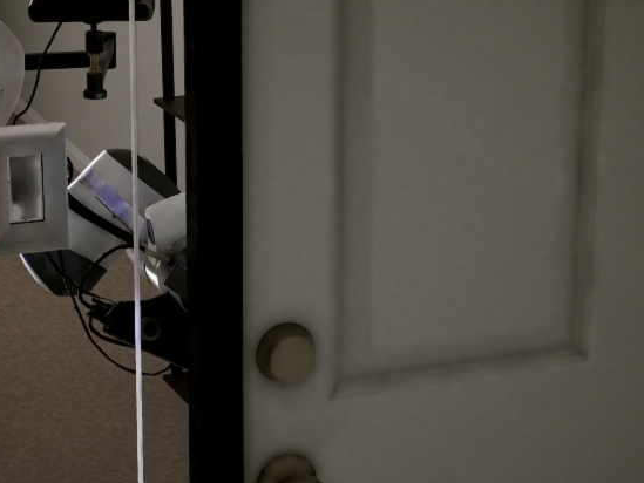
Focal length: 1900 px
**Question:** What's the depth to point (378,299)? Measure in m. Just the number.
**Answer:** 1.90

**Question:** What's the depth to the light switch at (17,229)? Measure in m. Just the number.
**Answer:** 1.79

**Question:** What's the depth to point (638,13)? Measure in m. Just the number.
**Answer:** 1.93

**Question:** What's the depth to point (425,183)? Measure in m. Just the number.
**Answer:** 1.89

**Question:** What's the depth to point (316,171)? Measure in m. Just the number.
**Answer:** 1.84

**Question:** What's the depth to point (82,201)? Measure in m. Just the number.
**Answer:** 2.10

**Question:** How distant is point (638,13) from the light switch at (17,229)? Measure in m. Just the number.
**Answer:** 0.66

**Question:** For this image, determine the depth of point (542,443). Measure in m. Just the number.
**Answer:** 2.03

